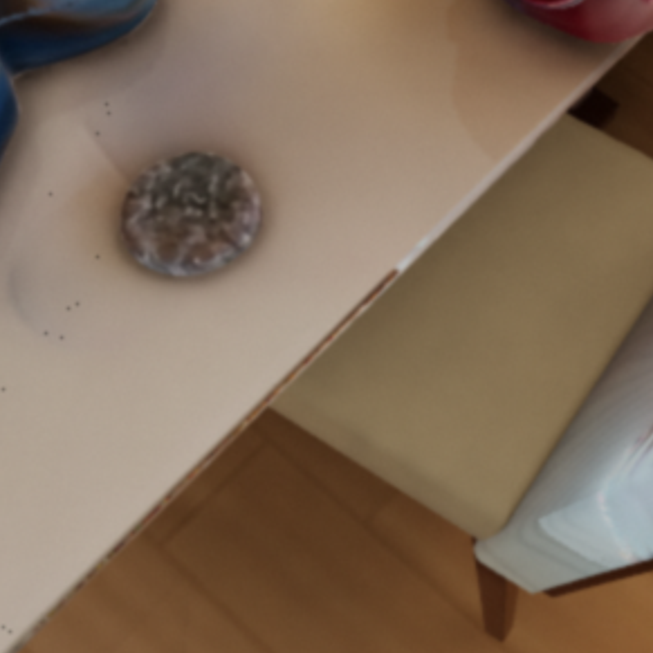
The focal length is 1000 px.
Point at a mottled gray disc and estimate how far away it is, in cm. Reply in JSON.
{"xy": [169, 203], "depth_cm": 46.6}
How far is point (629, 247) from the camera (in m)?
0.845
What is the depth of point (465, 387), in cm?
80.2
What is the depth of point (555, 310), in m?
0.824
